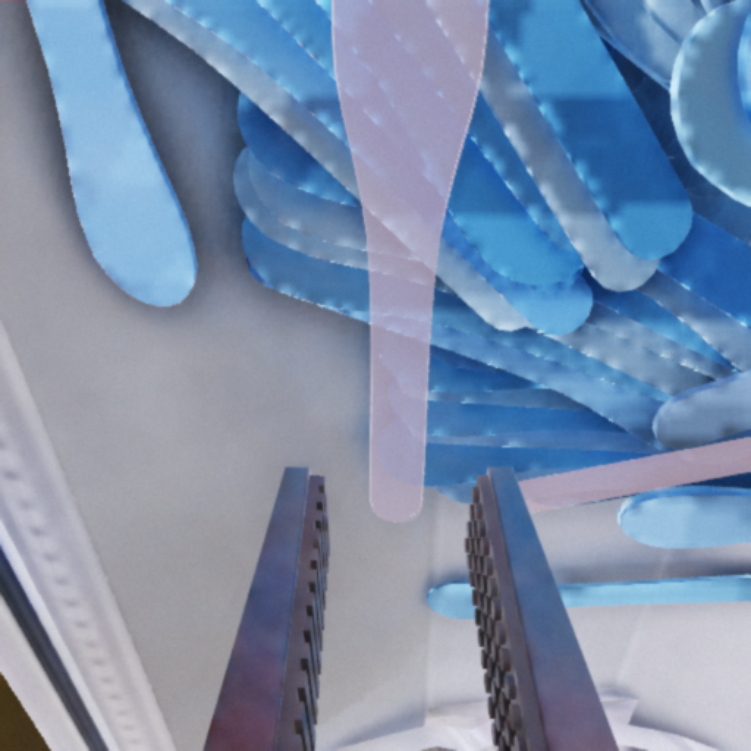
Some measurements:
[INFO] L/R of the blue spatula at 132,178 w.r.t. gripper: left
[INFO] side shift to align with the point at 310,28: 1.4 cm to the left
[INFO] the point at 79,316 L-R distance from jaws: 6.8 cm to the left
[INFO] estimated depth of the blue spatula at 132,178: 10.4 cm
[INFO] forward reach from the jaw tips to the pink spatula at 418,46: 1.8 cm
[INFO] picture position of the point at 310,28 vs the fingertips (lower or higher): higher
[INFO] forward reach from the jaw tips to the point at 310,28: 2.4 cm
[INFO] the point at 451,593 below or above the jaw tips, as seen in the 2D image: below
